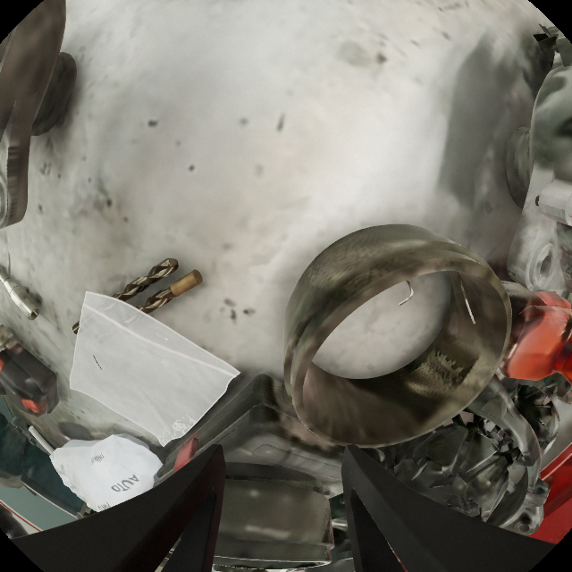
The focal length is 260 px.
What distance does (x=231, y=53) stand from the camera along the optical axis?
0.291 feet

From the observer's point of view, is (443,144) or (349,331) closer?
(443,144)

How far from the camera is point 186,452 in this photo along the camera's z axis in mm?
165

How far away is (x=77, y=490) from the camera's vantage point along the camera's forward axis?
0.601 feet

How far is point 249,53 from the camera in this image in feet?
0.293

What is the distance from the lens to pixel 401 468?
0.134m

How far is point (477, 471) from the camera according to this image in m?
0.103

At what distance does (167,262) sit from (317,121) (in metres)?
0.103

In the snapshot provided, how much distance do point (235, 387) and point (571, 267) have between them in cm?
21.0

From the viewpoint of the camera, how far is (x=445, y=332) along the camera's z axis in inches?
5.83

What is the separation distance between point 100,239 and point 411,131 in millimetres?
185

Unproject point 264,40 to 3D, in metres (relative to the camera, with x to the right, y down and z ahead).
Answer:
(-0.011, -0.121, 0.086)

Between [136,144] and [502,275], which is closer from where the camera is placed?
[136,144]

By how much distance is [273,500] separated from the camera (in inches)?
4.41

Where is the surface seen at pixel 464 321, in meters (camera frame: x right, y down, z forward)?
(0.106, 0.021, 0.128)

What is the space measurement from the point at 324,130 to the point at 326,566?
13.08 inches

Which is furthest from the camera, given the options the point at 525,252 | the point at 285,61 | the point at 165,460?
the point at 165,460
